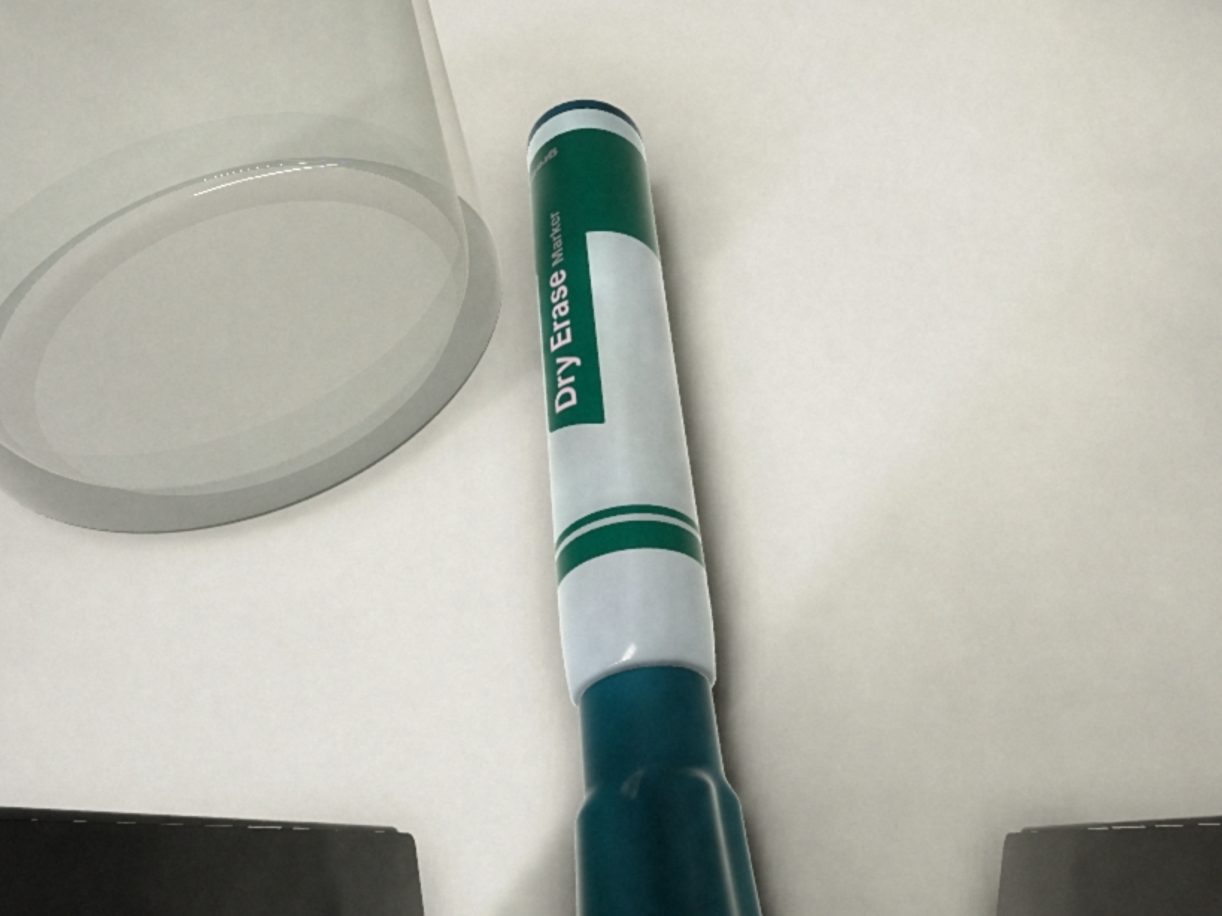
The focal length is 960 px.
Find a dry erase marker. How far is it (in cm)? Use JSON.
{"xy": [587, 308], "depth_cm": 12.5}
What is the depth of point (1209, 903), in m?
0.046
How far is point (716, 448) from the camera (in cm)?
13.3
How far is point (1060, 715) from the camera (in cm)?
10.8
